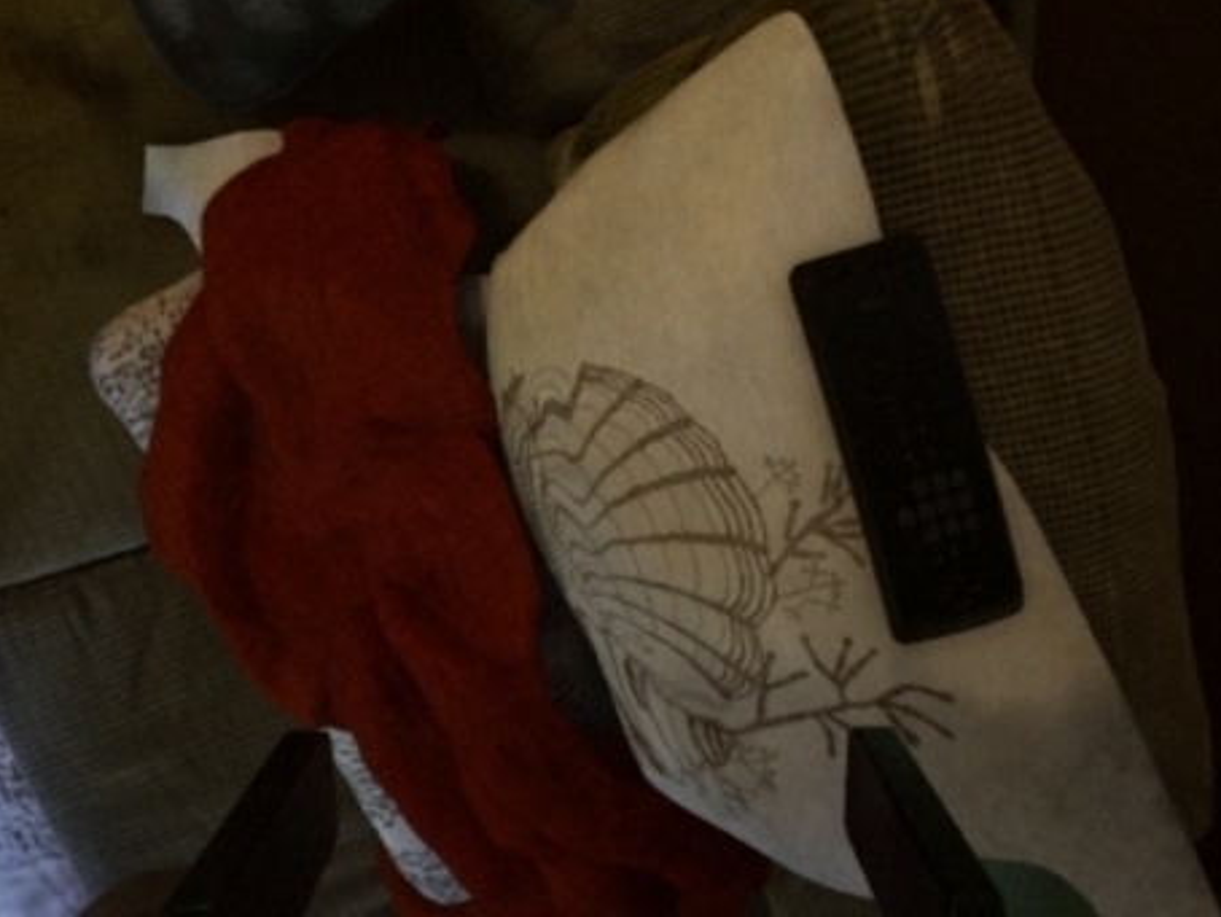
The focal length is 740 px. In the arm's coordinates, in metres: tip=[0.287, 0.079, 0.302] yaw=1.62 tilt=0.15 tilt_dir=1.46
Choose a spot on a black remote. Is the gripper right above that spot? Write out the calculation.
Black remote: at (966, 544)
Going straight down, the gripper lands at: (515, 411)
Gap right in the image ≈ 0.164 m
Gap up in the image ≈ -0.019 m
Image right, in the arm's axes = (cos(yaw), sin(yaw)) = (cos(1.62), sin(1.62)) = (-0.049, 0.999)
Image up, in the arm's axes = (-sin(yaw), cos(yaw)) = (-0.999, -0.049)
Move = gap right × image right + gap up × image up = 0.164 × (-0.049, 0.999) + (-0.019) × (-0.999, -0.049) = (0.011, 0.165) m
New position = tip + move = (0.287, 0.079) + (0.011, 0.165) = (0.298, 0.244) m
Distance to move = √(0.011² + 0.165²) = 0.165 m
Lined up (within 0.02 m)? 0.165 ≥ 0.02, so no
